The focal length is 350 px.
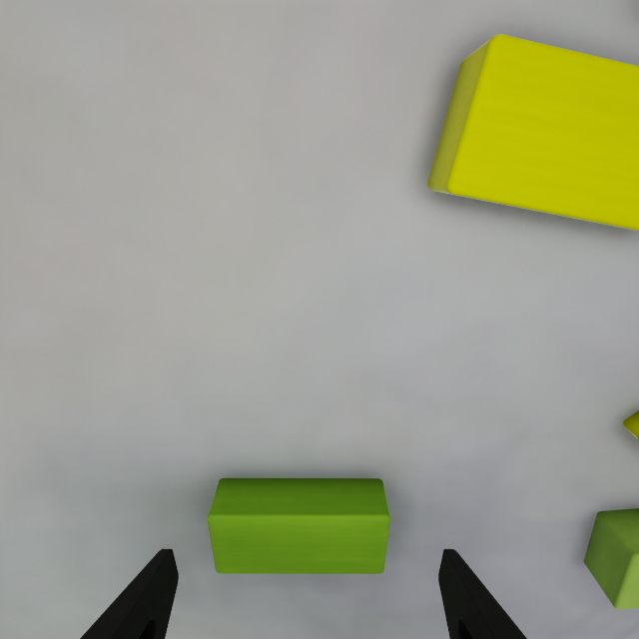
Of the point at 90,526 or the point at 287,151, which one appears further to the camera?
the point at 90,526

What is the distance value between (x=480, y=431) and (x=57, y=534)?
0.504 ft

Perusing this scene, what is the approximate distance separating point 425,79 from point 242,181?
45mm

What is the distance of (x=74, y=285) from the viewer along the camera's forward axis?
9.2 centimetres

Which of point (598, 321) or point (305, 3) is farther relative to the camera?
point (598, 321)

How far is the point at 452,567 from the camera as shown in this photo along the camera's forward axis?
9.5 cm

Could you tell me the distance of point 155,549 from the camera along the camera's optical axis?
13.2 centimetres

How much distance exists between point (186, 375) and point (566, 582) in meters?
0.168

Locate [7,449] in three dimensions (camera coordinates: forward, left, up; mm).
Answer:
(113, 100, -42)

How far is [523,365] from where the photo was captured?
0.101 metres

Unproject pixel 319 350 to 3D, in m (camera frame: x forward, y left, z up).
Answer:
(0.099, 0.000, -0.009)

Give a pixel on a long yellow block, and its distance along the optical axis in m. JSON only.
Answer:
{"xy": [514, 114], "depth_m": 0.064}

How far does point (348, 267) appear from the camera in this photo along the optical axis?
0.295 ft

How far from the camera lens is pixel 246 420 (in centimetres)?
10.9

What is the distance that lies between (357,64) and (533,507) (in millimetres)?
146

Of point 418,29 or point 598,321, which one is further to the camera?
point 598,321

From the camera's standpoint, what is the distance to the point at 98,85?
75 millimetres

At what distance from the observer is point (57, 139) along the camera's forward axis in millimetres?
78
